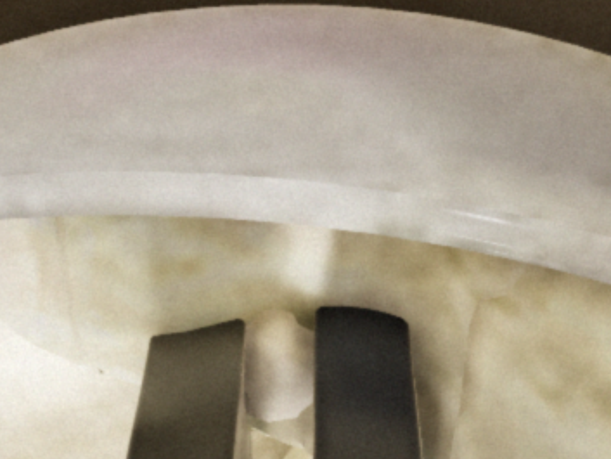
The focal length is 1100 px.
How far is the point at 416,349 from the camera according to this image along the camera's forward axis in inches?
3.34

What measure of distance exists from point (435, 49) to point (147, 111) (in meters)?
0.020

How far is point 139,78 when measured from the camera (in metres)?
0.065

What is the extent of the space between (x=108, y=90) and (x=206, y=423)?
25mm

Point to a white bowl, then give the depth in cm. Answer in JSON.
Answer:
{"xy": [321, 75], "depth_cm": 6.4}

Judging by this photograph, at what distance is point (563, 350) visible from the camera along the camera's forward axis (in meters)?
0.072

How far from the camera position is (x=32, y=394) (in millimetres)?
128

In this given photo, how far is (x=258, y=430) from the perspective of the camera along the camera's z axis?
89 mm

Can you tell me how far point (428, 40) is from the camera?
0.235 feet

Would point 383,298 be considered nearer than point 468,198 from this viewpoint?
No

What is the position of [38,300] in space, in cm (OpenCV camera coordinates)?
(-2.0, 0.5, 8.3)

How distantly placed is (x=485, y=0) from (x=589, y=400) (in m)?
0.059

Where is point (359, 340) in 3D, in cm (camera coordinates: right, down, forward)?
(0.4, 0.8, 8.3)

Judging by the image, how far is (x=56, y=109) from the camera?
6.2 cm

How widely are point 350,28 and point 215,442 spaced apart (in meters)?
0.029

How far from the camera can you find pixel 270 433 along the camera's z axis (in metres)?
0.089
